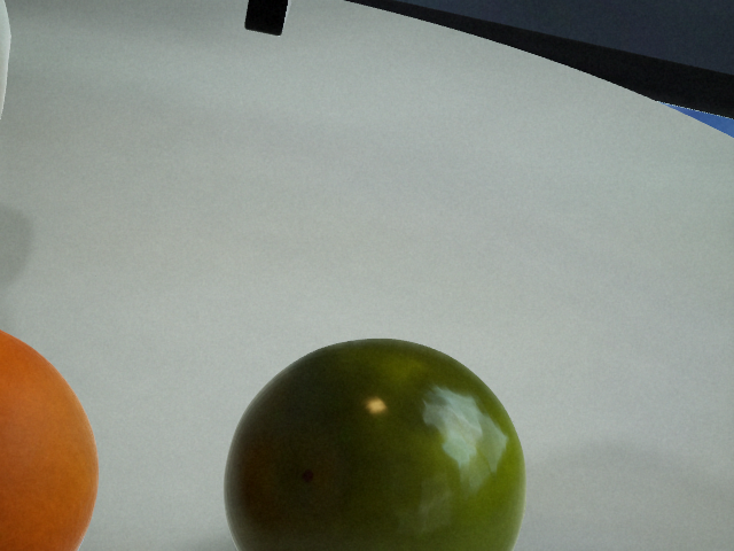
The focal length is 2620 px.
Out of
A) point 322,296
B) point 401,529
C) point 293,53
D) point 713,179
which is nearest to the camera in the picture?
point 401,529

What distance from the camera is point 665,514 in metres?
0.617

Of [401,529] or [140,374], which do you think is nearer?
[401,529]

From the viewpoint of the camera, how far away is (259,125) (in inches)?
35.39

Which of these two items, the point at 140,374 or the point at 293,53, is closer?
the point at 140,374

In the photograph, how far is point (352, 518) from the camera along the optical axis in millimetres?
522

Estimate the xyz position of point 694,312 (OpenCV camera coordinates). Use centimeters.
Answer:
(9.3, 1.1, 74.4)

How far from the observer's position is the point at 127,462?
63.4cm

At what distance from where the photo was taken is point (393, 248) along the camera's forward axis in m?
0.786

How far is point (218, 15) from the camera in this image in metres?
1.037

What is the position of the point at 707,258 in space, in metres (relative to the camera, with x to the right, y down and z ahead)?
(0.102, -0.005, 0.787)

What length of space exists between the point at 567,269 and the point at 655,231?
48 mm

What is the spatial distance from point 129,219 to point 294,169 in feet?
0.244

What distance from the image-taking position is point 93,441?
0.530 metres

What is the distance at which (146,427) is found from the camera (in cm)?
65.3

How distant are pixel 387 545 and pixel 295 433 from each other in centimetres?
3.0

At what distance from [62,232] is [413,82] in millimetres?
209

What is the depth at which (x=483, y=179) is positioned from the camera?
852 millimetres

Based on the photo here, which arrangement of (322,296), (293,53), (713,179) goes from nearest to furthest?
1. (322,296)
2. (713,179)
3. (293,53)

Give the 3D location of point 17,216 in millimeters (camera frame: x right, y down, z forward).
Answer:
(-107, -18, 801)

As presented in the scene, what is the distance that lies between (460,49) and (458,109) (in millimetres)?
81

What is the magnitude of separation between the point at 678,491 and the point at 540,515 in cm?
3.8
